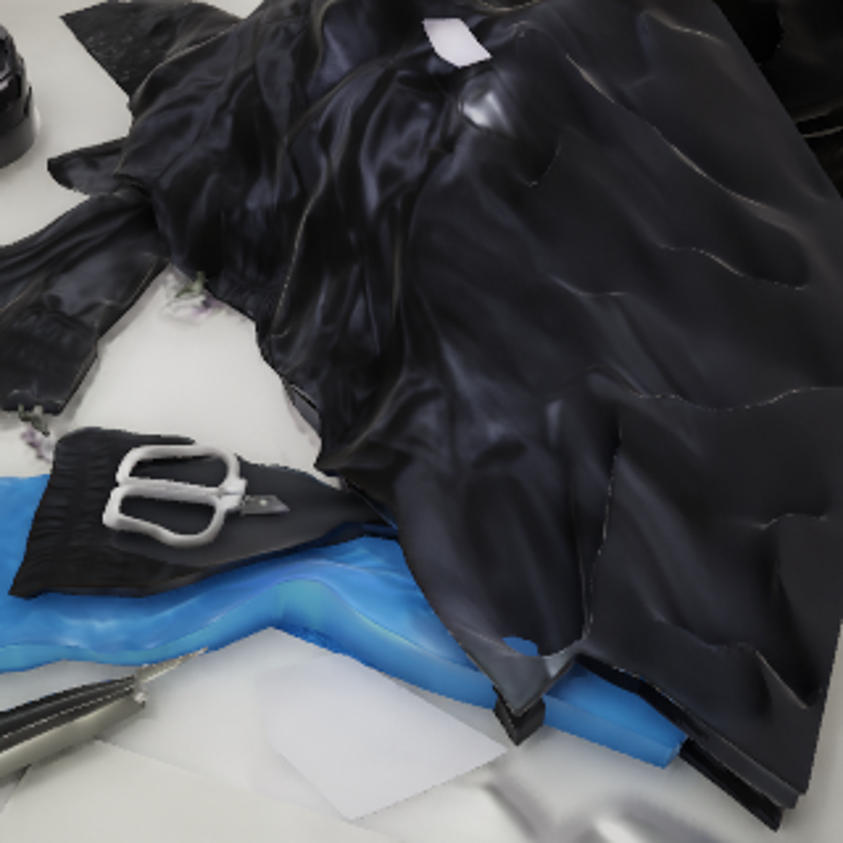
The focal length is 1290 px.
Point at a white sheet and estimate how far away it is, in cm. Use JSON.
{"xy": [401, 736], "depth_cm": 53.2}
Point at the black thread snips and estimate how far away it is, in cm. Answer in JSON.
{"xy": [48, 728], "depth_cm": 51.8}
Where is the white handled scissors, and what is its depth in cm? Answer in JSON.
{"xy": [151, 451], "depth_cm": 62.6}
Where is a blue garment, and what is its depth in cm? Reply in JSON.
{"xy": [362, 594], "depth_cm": 54.2}
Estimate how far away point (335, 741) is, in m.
0.531
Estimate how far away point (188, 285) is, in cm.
71.7
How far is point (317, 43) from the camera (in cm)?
72.3
